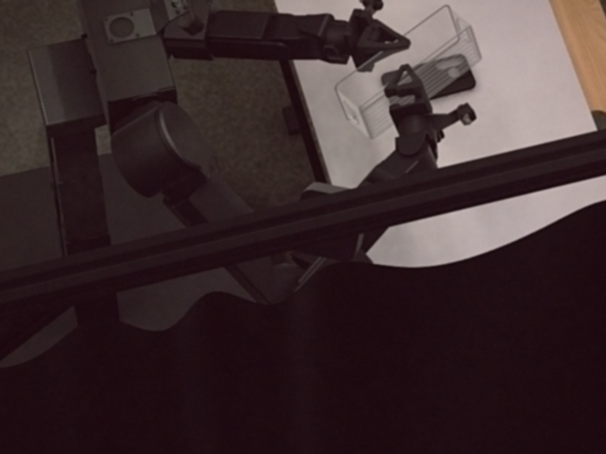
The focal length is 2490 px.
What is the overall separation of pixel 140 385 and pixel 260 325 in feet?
0.56

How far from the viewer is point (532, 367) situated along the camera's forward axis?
308.9 cm

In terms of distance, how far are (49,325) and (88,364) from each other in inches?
77.00

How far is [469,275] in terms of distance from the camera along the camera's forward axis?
2.77 m

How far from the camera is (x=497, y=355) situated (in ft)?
9.86

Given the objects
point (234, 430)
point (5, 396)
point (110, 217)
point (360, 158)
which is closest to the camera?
point (5, 396)

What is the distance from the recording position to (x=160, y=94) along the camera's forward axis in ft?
12.94

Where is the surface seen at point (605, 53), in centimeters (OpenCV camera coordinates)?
(56.2, -32.1, 461.8)

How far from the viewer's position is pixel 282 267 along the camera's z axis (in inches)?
162.48

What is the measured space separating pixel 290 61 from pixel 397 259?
1.538ft

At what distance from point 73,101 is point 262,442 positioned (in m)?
1.18

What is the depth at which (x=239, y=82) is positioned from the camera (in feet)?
17.34

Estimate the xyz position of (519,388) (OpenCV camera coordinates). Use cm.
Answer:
(27.2, 20.4, 312.7)

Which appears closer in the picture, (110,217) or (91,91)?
(91,91)

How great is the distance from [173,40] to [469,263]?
1.77m

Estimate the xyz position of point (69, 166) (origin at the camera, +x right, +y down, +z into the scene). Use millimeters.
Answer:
(-392, -101, 4186)

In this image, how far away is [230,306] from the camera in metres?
2.73

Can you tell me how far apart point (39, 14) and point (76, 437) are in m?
2.58

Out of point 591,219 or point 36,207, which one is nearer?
point 591,219

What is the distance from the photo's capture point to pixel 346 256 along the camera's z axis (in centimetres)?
286.9

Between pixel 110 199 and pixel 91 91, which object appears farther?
pixel 110 199

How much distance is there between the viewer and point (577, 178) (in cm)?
282.6

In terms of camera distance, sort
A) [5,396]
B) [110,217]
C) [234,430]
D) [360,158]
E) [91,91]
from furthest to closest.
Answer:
[110,217], [360,158], [91,91], [234,430], [5,396]
